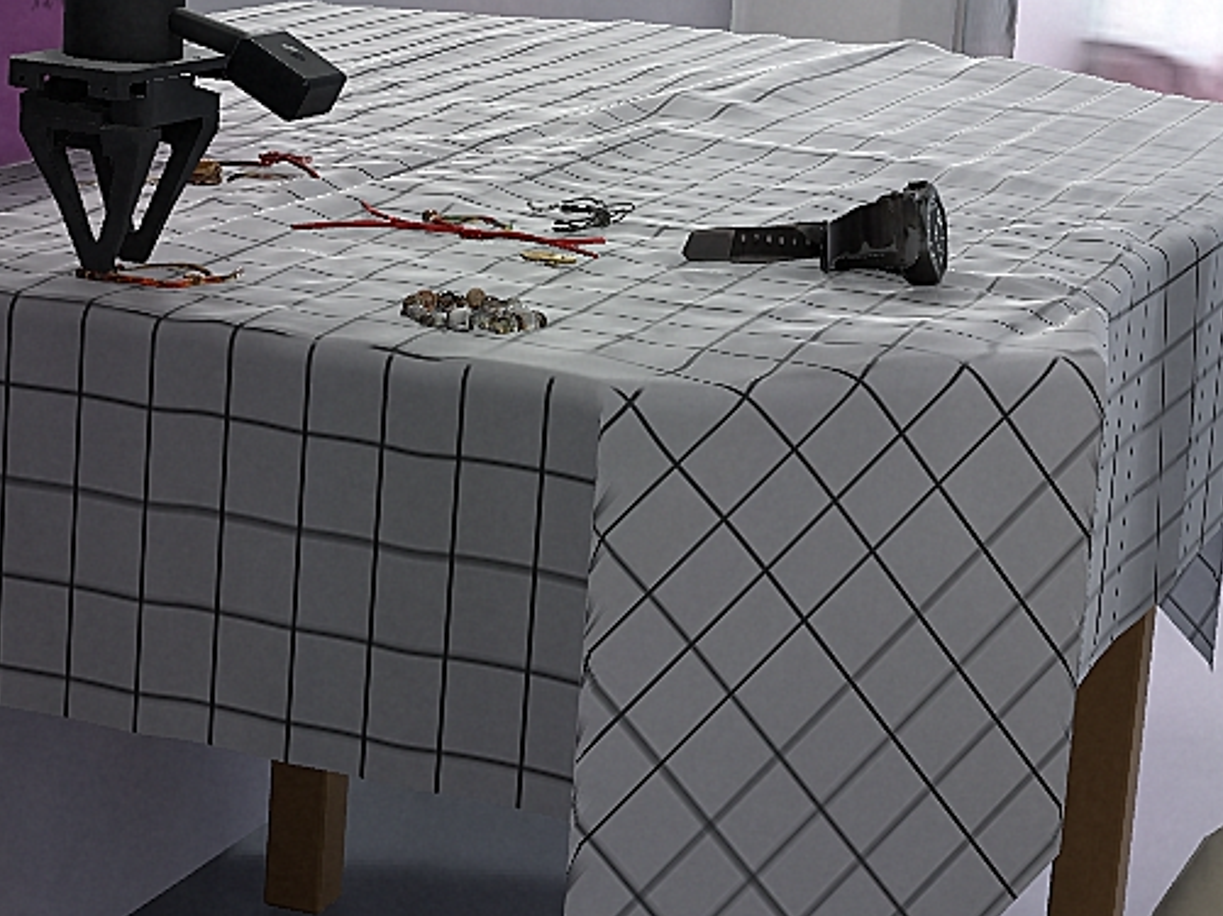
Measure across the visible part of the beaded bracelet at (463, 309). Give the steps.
Physical size ≈ 6.6 cm
Opposite edges: (403, 306), (543, 314)
Size in the image = √((543 − 403)² + (314 − 306)²) = 140 px
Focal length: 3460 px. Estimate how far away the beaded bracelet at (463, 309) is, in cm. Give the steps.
Depth = focal length × physical size ÷ size in the image = 3460 × 6.6 ÷ 140 = 163.1 cm
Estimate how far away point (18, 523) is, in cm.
162.8
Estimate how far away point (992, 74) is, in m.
2.65
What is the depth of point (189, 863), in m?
2.88
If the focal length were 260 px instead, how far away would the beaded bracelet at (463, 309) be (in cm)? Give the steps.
Depth = focal length × physical size ÷ size in the image = 260 × 6.6 ÷ 140 = 12.3 cm
